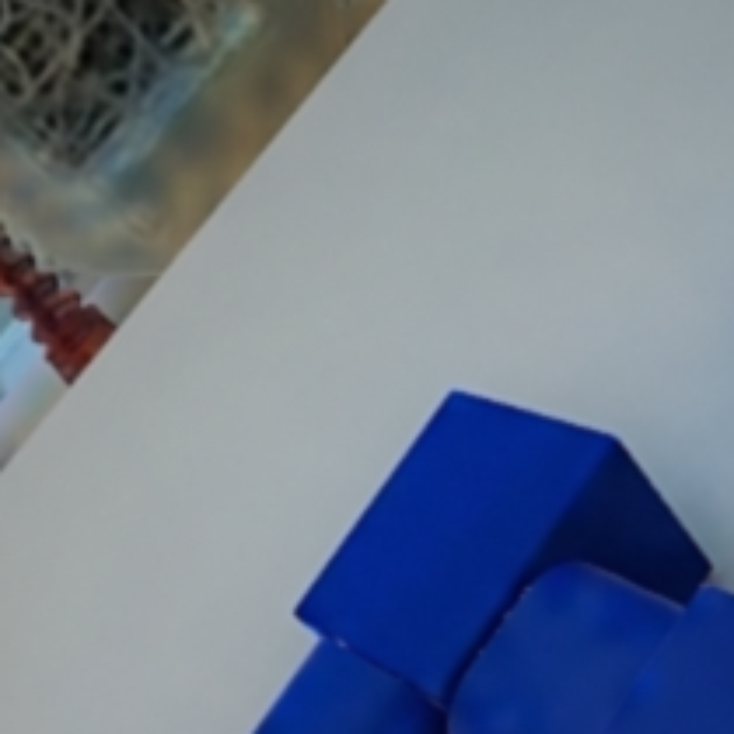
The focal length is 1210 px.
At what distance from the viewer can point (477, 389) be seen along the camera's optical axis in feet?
0.695

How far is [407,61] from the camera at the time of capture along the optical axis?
305 mm

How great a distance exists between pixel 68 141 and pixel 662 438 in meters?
0.943

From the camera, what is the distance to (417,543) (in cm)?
14.9

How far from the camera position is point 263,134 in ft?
3.730

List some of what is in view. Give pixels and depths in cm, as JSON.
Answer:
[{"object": "reddish-brown ridged spike", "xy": [50, 305], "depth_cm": 102.0}]

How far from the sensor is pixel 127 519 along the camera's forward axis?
252 mm

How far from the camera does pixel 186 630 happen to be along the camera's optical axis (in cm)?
21.7

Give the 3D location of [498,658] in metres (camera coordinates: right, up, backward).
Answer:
(0.015, -0.033, -0.131)

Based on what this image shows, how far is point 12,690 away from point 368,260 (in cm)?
11.5

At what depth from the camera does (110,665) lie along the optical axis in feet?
0.735

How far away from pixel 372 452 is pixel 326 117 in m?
0.121

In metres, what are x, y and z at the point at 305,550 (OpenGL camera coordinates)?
(-0.011, -0.033, -0.211)

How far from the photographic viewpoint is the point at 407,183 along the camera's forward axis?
0.270 meters

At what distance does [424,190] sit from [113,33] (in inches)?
33.65
